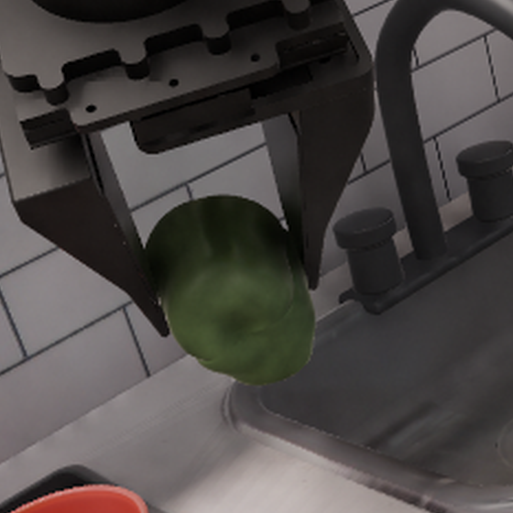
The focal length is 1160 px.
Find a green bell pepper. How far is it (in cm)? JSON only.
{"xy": [252, 265], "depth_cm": 31.7}
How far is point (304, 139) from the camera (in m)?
0.292
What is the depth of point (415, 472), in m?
0.381
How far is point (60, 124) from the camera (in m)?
0.274
